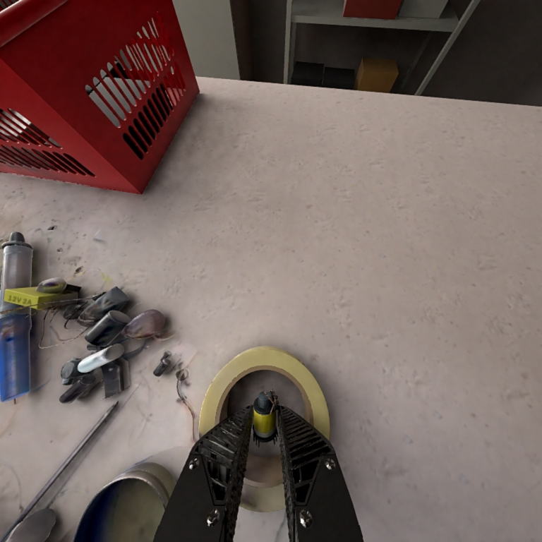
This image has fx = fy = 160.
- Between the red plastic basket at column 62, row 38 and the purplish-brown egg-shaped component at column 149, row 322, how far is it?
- approximately 237 mm
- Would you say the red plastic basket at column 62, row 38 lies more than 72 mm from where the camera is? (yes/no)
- yes
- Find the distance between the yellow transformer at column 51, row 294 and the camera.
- approximately 157 mm
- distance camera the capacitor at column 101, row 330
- approximately 149 mm
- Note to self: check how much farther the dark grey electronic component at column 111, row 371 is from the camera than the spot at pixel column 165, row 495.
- approximately 34 mm
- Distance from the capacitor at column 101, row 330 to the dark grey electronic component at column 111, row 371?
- approximately 39 mm
